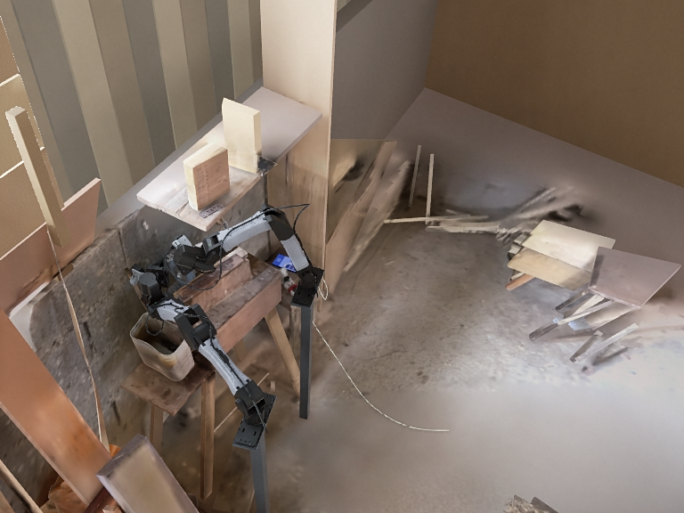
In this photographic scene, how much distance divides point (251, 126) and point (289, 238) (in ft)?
1.392

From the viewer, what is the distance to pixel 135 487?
76.68 inches

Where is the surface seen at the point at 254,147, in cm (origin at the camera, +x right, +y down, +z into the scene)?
(-32.3, -40.1, 235.5)

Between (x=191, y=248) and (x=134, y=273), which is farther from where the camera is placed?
(x=134, y=273)

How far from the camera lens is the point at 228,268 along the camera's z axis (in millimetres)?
2413

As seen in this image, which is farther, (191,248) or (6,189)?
(191,248)

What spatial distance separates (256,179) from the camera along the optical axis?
7.972 feet

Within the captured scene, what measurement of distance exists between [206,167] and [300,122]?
64.8 centimetres

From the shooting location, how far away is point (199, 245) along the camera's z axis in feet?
8.110

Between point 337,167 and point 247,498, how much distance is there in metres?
1.660

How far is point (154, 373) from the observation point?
98.01 inches

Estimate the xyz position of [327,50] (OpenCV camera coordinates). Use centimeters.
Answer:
(-6.0, -83.6, 259.6)

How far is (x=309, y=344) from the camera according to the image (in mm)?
2800

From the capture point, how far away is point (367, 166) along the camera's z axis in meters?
3.539

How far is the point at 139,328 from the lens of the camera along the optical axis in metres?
2.432

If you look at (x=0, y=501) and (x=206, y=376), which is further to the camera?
(x=206, y=376)

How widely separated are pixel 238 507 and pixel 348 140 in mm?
1841

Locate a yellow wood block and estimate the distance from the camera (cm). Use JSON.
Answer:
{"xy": [207, 164], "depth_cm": 217.9}
